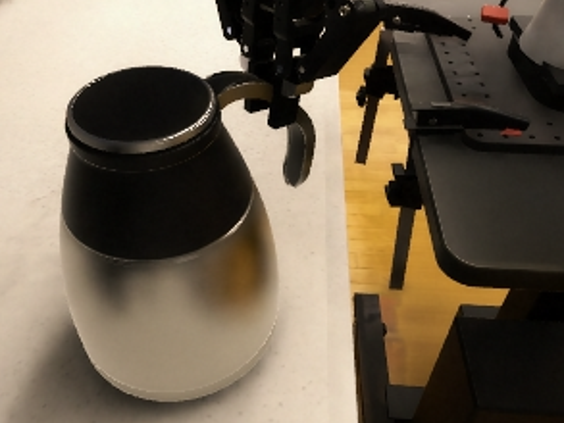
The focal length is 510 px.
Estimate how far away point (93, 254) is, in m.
0.283
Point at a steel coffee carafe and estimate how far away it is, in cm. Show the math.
Pixel: (206, 312)
Edge pixels: (59, 240), (273, 234)
Span in pixels = sqrt((273 - 59)^2 + (240 - 234)^2) = 214 px
True span ≈ 12.9 cm
Depth = focal length * true span / span in pixels = 510 * 12.9 / 214 = 30.7 cm
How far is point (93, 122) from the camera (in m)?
0.261
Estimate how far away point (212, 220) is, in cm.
28.3
